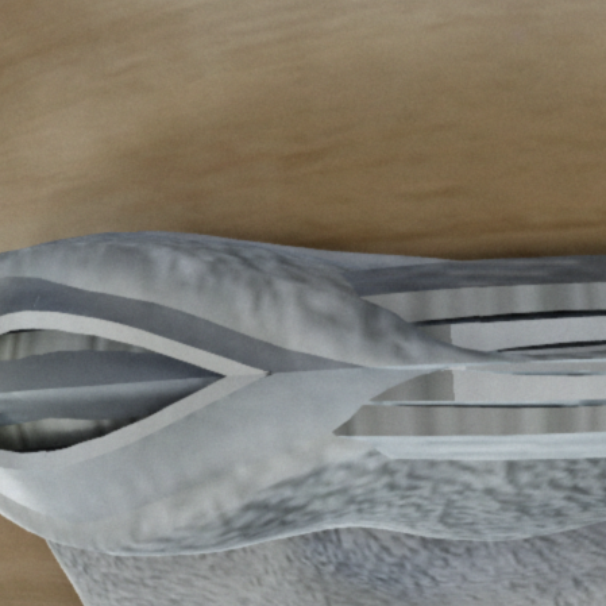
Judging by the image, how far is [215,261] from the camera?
7.1 cm

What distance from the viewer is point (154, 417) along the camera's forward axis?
2.62 inches

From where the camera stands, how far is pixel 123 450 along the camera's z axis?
6.7 cm

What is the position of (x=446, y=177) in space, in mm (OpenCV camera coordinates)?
(20, -18, 96)

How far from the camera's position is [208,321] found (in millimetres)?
68

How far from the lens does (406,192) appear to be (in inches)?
3.86

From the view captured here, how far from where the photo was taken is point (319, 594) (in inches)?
4.40

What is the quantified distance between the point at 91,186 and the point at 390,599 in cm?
8.4

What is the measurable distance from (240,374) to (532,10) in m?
0.061

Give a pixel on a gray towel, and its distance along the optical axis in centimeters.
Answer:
(269, 500), 7.1 centimeters

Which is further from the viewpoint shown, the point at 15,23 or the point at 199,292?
the point at 15,23

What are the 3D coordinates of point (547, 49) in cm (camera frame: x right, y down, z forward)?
(3.1, -3.6, 8.6)

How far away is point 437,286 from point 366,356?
0.034ft

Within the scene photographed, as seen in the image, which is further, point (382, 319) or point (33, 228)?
point (33, 228)

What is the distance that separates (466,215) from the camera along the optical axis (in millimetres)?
98

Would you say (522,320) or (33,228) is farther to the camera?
(33,228)

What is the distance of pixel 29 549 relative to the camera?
0.145 metres

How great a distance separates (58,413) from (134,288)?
19 millimetres
